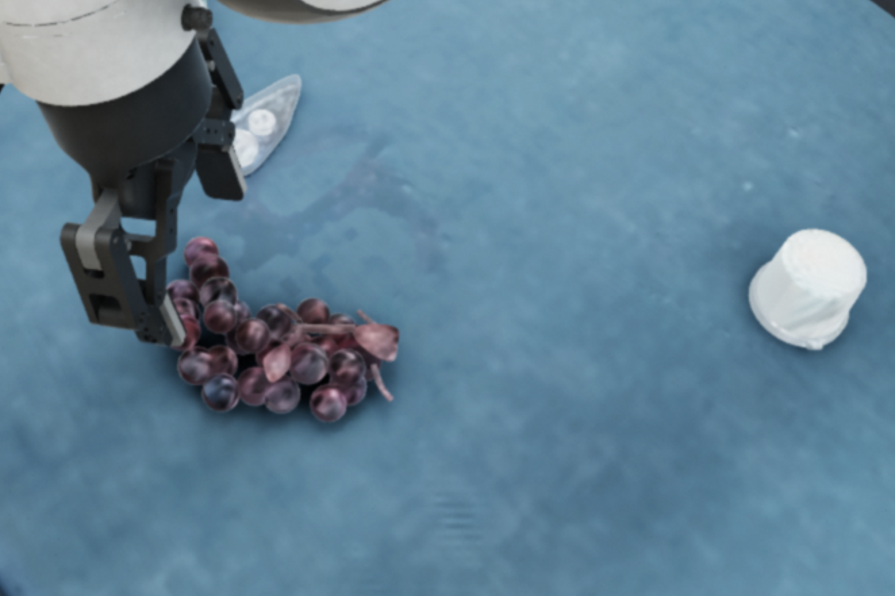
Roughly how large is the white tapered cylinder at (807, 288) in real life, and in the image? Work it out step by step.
True size ~ 6.2 cm
Endpoints: (781, 328), (841, 238)
Size in pixels = sqrt((841 - 781)**2 + (328 - 238)**2) = 108 px
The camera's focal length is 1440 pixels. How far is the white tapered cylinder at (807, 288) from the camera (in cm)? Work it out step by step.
Distance from the camera = focal length * true size / size in pixels = 1440 * 6.2 / 108 = 82.7 cm
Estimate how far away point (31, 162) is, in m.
0.864
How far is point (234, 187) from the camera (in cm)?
74.5
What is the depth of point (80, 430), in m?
0.757
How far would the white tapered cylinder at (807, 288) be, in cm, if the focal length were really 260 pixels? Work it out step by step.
Distance from the camera = focal length * true size / size in pixels = 260 * 6.2 / 108 = 14.9 cm
